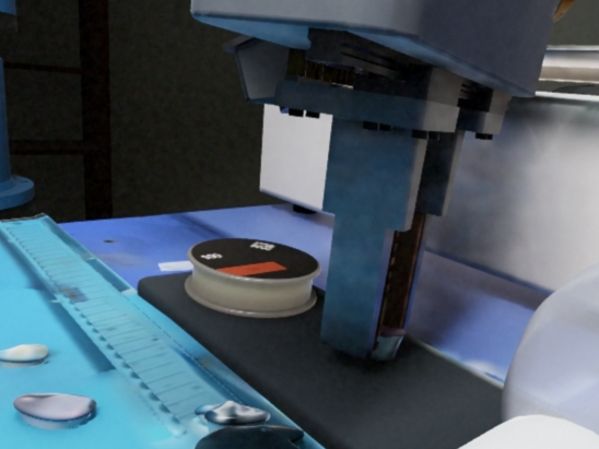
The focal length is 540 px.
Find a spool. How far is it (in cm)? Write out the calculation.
Location: (272, 276)
Edge pixels: (192, 272), (311, 284)
Span in the image = √((311 − 192)² + (284 − 272)²) = 120 px
Real span ≈ 4.3 cm
Distance from the camera = focal length × real span / span in the image = 540 × 4.3 / 120 = 19.4 cm
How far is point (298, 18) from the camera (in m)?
0.09
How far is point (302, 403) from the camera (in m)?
0.14
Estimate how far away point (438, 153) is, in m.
0.16
